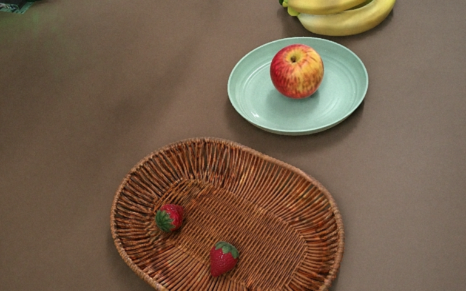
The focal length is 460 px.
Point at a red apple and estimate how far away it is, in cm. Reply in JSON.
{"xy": [306, 68], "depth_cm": 61.3}
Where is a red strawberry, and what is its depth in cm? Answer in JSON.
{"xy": [163, 218], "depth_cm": 53.3}
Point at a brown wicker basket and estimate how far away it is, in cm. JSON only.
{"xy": [142, 234], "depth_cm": 55.4}
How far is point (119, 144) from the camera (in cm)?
67.0
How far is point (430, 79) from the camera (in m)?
0.67
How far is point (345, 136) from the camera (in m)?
0.62
